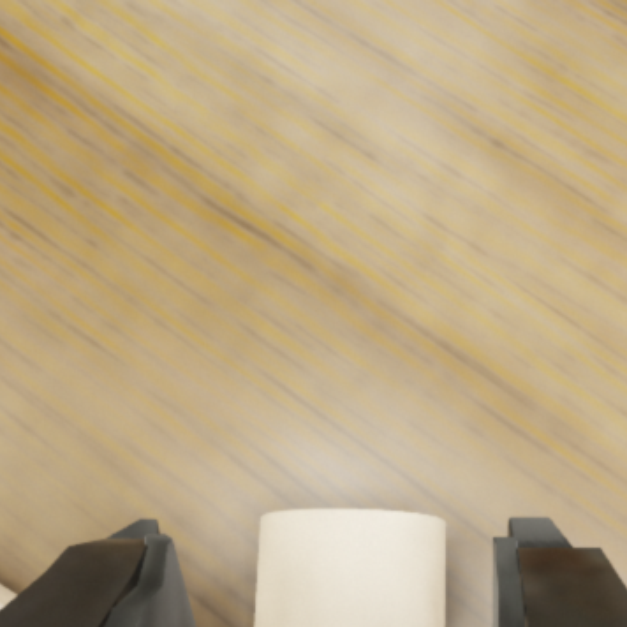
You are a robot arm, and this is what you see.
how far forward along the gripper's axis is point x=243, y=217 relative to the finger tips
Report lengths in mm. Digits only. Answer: 75
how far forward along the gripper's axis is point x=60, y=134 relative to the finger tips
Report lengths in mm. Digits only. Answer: 87
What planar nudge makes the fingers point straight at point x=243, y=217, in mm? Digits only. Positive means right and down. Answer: [-25, -30]
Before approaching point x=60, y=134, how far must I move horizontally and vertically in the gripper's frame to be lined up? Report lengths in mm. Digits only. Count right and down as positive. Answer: [-62, -43]
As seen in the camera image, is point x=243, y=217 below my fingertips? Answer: no
